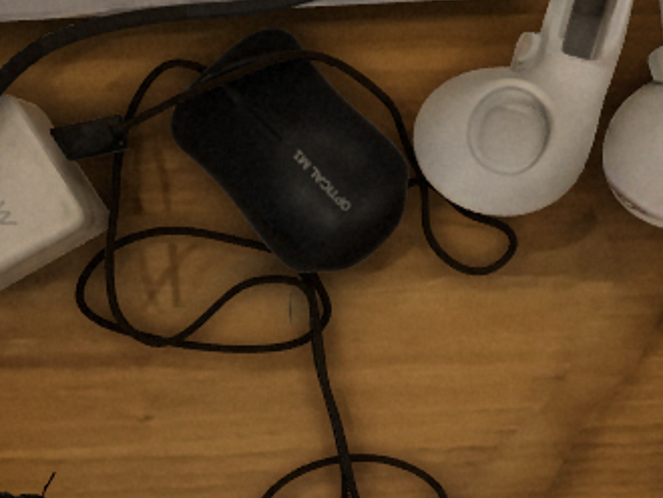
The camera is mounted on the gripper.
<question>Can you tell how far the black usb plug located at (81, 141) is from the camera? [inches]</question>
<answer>~14.0 inches</answer>
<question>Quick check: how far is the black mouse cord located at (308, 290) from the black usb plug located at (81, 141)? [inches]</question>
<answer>~4.2 inches</answer>
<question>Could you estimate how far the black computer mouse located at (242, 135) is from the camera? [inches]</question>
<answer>~13.4 inches</answer>
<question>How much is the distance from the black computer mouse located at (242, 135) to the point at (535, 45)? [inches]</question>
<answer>~4.7 inches</answer>
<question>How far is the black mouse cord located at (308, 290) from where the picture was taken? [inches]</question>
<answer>~14.0 inches</answer>
